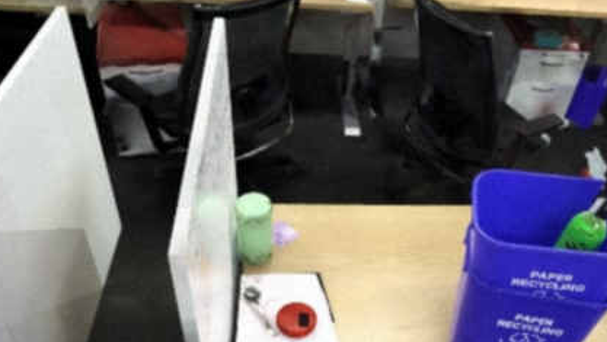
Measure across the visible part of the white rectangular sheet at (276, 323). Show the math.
Real span ≈ 21.9 cm
Edges: (237, 329), (333, 315)
Apparent span = sqrt((333 - 237)^2 + (329 - 315)^2) = 97 px
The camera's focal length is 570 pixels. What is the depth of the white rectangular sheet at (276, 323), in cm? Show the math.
Distance = focal length * real span / apparent span = 570 * 21.9 / 97 = 128.7 cm
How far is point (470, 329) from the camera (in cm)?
112.6
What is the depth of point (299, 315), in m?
1.289
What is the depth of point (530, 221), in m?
1.135
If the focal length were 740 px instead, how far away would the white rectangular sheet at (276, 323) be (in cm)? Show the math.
Distance = focal length * real span / apparent span = 740 * 21.9 / 97 = 167.1 cm
